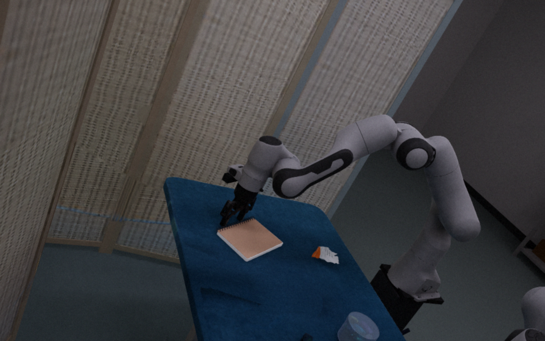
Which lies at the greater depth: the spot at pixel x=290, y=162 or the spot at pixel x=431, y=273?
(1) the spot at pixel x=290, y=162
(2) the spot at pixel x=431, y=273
2
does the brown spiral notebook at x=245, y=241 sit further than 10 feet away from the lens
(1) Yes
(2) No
2
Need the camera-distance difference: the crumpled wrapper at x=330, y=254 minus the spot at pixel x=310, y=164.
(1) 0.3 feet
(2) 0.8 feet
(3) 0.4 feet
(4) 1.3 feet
2
